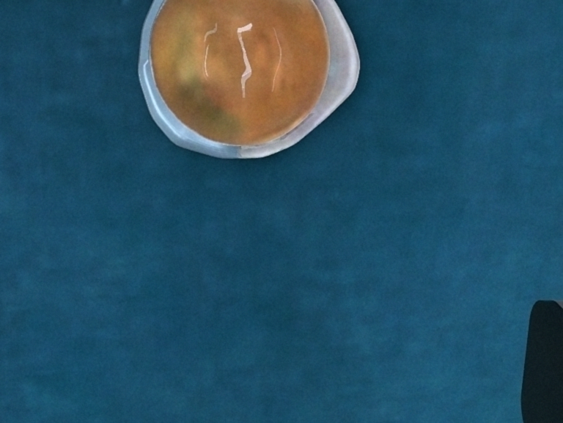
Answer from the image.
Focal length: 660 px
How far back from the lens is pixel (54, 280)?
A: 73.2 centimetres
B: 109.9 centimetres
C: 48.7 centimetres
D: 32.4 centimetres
D
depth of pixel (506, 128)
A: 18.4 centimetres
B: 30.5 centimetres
B
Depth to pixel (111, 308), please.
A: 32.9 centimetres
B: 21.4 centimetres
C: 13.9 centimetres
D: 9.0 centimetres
A
